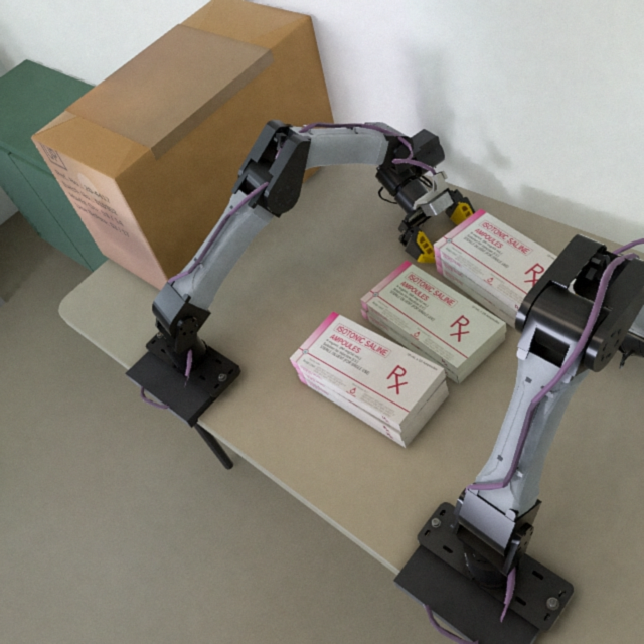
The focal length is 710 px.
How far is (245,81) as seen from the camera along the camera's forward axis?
4.189 feet

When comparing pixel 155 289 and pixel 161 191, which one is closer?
pixel 161 191

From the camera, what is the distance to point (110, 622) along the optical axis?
1.810 meters

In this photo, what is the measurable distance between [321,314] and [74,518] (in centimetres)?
116.9

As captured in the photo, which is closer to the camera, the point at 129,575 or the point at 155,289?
the point at 155,289

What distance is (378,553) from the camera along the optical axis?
99.1cm

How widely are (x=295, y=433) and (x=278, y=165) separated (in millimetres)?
424

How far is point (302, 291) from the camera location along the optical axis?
1.332 m

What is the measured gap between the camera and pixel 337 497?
105.8 cm

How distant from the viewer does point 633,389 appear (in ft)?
3.442

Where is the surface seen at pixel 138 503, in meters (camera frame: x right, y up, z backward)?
(-0.517, -0.511, -2.006)

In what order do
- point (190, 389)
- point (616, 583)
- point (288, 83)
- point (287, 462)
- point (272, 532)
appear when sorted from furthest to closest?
1. point (272, 532)
2. point (288, 83)
3. point (190, 389)
4. point (287, 462)
5. point (616, 583)

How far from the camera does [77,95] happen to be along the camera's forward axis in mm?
2253

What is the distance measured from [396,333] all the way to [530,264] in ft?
0.797

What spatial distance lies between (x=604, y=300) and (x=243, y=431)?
0.654 metres

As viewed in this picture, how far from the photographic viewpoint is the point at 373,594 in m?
1.694

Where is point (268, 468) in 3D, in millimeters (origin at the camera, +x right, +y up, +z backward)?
(-84, -229, -1117)
